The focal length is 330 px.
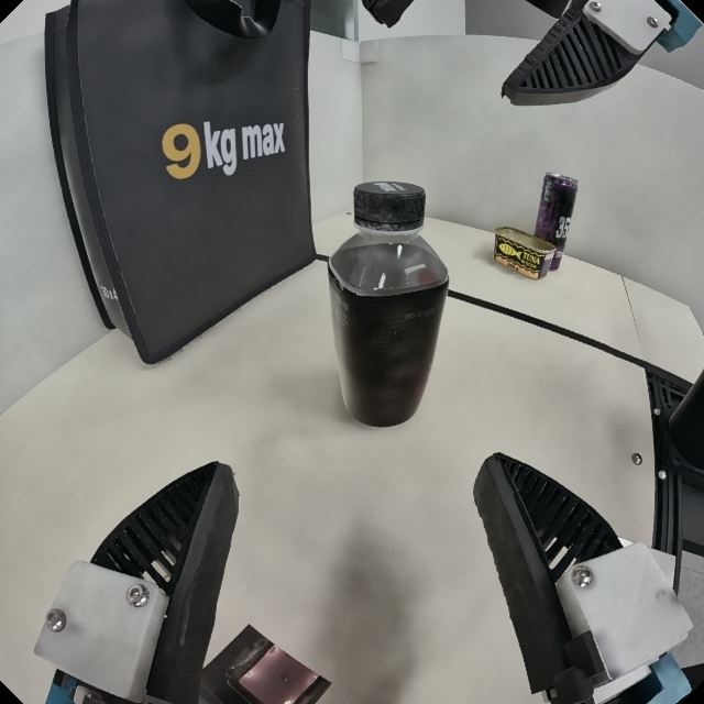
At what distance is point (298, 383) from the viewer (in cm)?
28.5

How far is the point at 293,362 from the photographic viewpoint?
1.007 ft

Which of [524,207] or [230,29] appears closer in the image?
[230,29]

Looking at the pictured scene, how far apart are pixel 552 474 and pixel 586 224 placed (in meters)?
0.522

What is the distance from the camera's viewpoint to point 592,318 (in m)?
0.361

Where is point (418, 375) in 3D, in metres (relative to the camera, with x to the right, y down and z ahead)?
(0.044, 0.016, 0.215)

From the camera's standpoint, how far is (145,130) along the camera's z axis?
19.0cm

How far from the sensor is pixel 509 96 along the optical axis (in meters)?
0.108

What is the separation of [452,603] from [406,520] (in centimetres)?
6.1

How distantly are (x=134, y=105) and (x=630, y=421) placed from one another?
0.511 meters

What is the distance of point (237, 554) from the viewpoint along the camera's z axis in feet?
0.552

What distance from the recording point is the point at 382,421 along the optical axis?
0.238m

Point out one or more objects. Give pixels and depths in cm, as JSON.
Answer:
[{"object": "gray bag", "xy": [167, 141], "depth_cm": 20.7}, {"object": "black bottle", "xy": [404, 303], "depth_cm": 17.2}, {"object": "rectangular tin", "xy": [521, 261], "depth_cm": 43.8}, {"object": "drink can", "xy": [559, 215], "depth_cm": 40.3}]

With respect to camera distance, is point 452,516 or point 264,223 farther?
point 264,223

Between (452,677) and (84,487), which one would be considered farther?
(84,487)

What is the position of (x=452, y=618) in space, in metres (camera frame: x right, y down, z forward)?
(0.056, 0.147, 0.136)

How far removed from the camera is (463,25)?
101.7 centimetres

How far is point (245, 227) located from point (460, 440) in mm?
293
